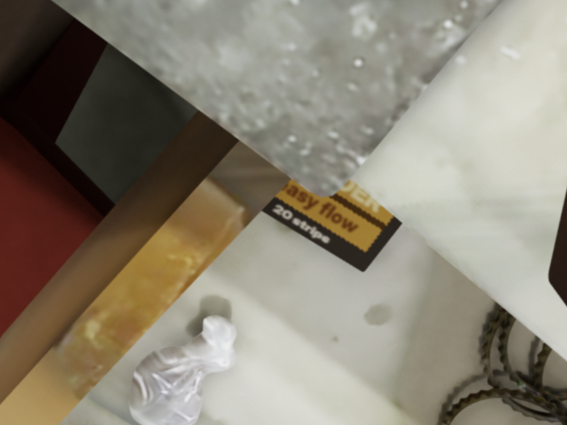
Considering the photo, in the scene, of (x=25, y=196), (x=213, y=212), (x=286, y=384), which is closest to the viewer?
(x=213, y=212)

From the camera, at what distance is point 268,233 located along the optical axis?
0.336 m

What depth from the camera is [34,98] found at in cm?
61.1

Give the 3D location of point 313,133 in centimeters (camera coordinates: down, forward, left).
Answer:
(-1.5, 15.7, -0.6)

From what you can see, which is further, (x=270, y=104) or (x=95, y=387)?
(x=95, y=387)

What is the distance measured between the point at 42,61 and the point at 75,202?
0.207 m

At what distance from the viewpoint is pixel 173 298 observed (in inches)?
9.75

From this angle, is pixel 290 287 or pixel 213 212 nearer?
pixel 213 212

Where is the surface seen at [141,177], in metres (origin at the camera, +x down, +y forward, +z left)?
(-0.014, 0.332, 0.059)

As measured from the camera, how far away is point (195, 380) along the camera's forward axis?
347 mm

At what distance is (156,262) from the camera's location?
24.3 centimetres

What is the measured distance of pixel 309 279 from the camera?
0.346 meters

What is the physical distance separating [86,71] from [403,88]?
61.5 centimetres

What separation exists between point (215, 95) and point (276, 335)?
21.8 centimetres

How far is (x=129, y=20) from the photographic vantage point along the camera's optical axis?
0.146m

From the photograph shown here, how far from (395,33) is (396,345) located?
0.233 meters

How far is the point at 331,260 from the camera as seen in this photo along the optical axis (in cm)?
34.2
